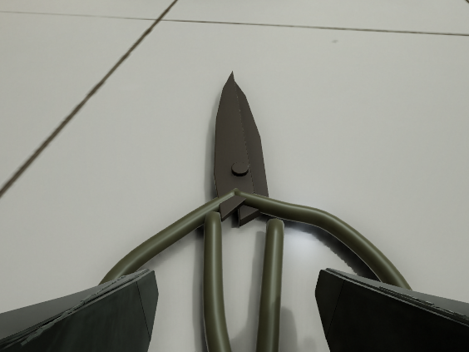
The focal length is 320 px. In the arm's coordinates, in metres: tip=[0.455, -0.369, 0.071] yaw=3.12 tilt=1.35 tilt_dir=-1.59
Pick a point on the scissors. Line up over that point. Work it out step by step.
Scissors: at (244, 185)
Spot straight below the gripper: (236, 302)
Offset right in the image ≈ 0.005 m
Offset up in the image ≈ 0.047 m
Image right, in the arm's axes = (cos(yaw), sin(yaw)) = (cos(3.12), sin(3.12)) = (-1.000, 0.022)
Image up, in the arm's axes = (-sin(yaw), cos(yaw)) = (-0.022, -1.000)
Move = offset right · image right + offset up · image up = 0.005 · (-1.000, 0.022) + 0.047 · (-0.022, -1.000) = (-0.006, -0.047) m
New position = tip + move = (0.455, -0.369) + (-0.006, -0.047) = (0.449, -0.416) m
Length of the move = √((-0.006)² + (-0.047)²) = 0.047 m
Lined up already (within 0.02 m)? 0.047 ≥ 0.02, so no
